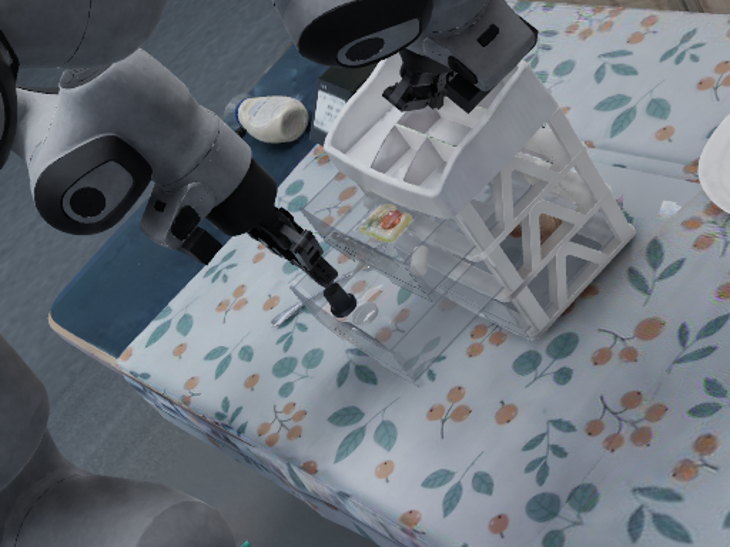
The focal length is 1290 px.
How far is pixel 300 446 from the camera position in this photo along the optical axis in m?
1.387

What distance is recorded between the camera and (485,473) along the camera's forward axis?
1.221 metres

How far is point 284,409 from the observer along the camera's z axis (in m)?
1.444

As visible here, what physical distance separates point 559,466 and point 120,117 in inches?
20.03

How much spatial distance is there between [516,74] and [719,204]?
24.8 cm

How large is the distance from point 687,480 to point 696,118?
18.71 inches

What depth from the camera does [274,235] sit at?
4.169 ft

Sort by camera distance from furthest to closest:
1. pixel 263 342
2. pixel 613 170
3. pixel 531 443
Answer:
pixel 263 342 > pixel 613 170 > pixel 531 443

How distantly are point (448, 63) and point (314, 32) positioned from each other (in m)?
0.154

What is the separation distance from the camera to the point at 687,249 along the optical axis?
4.207 feet

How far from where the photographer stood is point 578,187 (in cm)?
132.6

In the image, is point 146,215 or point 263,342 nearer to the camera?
point 146,215

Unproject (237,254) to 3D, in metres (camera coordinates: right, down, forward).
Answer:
(-0.170, -0.026, 1.721)

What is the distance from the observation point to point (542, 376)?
1.270m

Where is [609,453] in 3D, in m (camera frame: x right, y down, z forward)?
(0.220, 0.162, 1.159)

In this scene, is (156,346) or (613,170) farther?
(156,346)

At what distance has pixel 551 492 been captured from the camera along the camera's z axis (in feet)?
3.819
